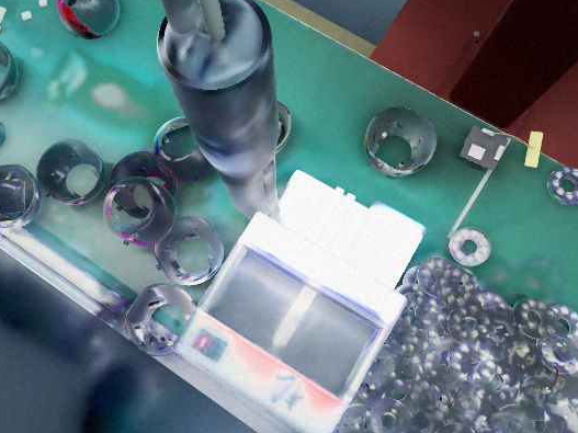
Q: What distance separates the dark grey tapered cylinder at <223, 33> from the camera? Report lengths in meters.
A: ~0.180 m.
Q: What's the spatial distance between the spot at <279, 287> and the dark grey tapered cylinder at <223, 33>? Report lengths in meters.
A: ~0.243 m.
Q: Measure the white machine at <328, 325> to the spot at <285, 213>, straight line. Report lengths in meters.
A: ~0.105 m.
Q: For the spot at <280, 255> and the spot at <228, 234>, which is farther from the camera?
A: The spot at <228, 234>.
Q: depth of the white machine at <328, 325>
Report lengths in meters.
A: ~0.383 m.
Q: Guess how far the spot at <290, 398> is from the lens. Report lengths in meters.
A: ~0.344 m.
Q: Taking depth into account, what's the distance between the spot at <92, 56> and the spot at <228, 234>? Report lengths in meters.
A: ~0.277 m.
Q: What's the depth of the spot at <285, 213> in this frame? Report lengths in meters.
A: ~0.429 m.
